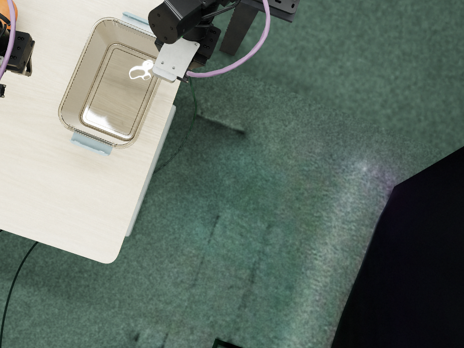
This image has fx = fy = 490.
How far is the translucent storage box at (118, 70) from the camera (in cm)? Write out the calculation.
True size ≈ 28.6 cm
Endpoints: (87, 149), (140, 17)
Size in the image = √((140 - 87)² + (149 - 17)²) = 142 px
Depth = focal length · true size / size in the image = 490 · 28.6 / 142 = 98.7 cm
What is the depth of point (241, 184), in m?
1.70
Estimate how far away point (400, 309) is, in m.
1.37
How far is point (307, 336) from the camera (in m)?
1.70
